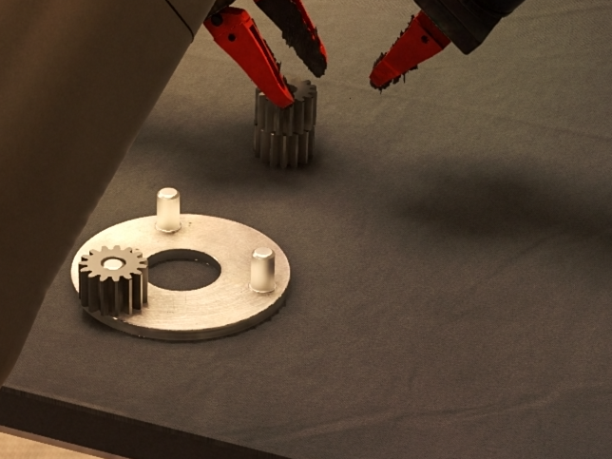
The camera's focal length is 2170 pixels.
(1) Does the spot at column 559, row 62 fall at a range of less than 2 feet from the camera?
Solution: no
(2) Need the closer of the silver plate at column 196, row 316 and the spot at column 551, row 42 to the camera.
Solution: silver plate at column 196, row 316
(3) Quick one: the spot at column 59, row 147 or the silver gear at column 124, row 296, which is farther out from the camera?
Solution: silver gear at column 124, row 296
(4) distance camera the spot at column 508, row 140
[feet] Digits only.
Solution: 5.1
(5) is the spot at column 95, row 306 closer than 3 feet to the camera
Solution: no
